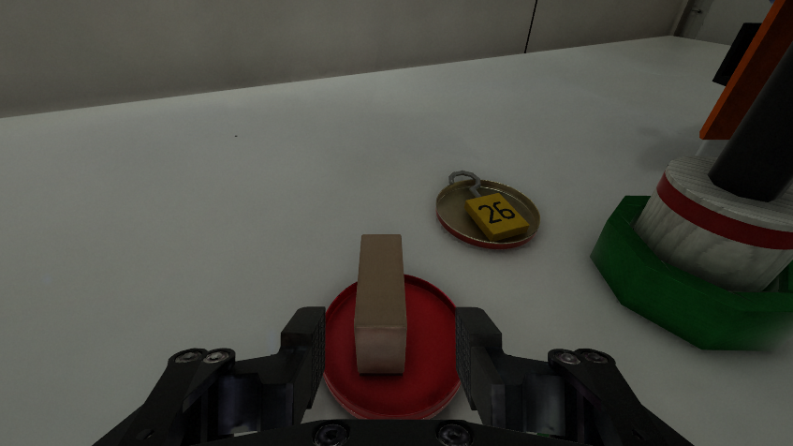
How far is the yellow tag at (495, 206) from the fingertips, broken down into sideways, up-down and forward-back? Right by 69 mm, then up by 32 mm, then forward by 117 mm
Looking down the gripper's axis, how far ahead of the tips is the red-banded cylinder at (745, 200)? Roughly 39 mm
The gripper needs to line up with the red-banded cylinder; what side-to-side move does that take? Right by 145 mm
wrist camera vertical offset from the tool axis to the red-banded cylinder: Up by 39 mm
